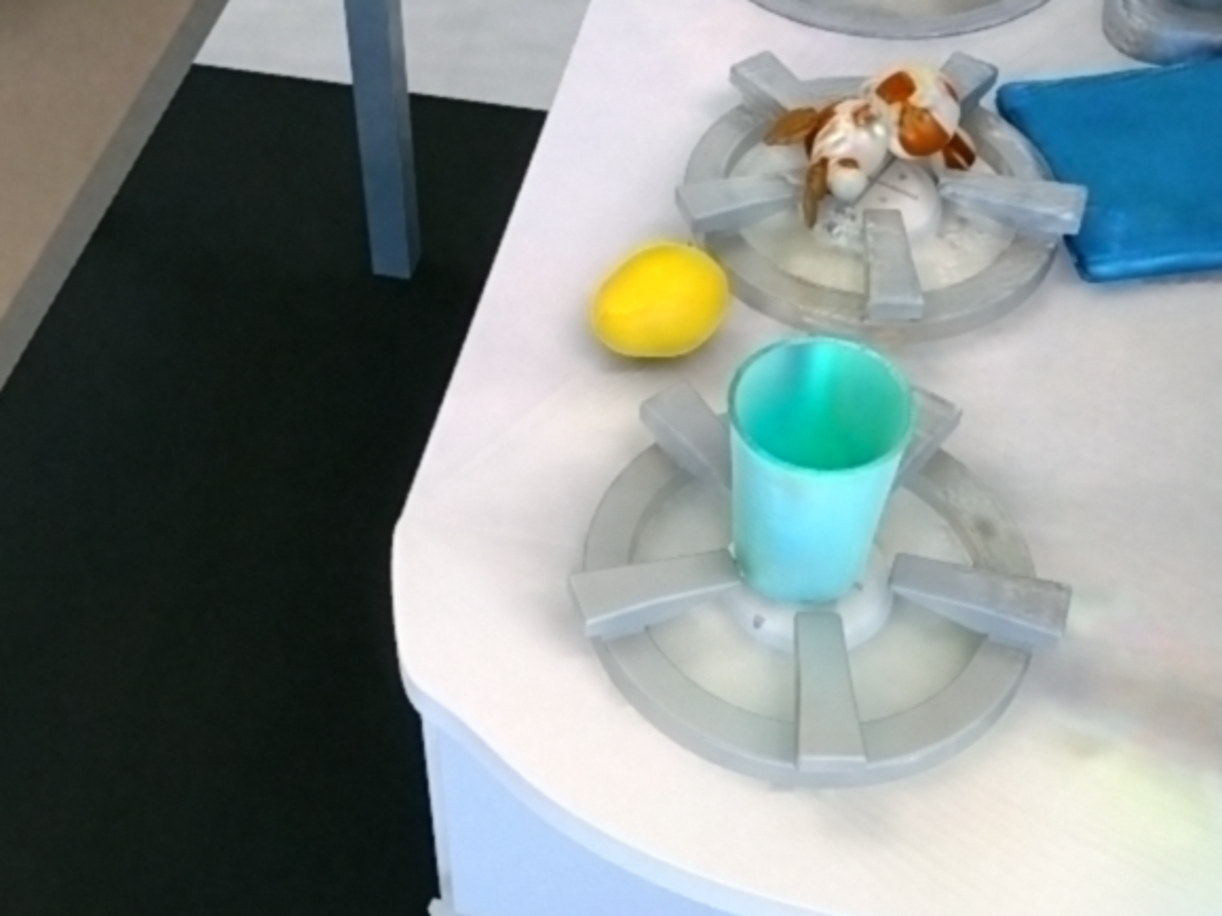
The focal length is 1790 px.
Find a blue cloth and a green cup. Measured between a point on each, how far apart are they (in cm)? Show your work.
Blue cloth: pixel (1212, 184), depth ≈ 62.6 cm
Green cup: pixel (828, 395), depth ≈ 49.5 cm
Offset in the image plane ≈ 17.8 cm
Depth offset = 62.6 − 49.5 = 13.1 cm
Straight-line distance = √(offset in the image plane² + depth offset²) = √(17.8² + 13.1²) = 22.1 cm
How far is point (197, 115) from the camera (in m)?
1.48
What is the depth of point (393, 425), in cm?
124.1
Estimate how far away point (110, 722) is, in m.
1.09
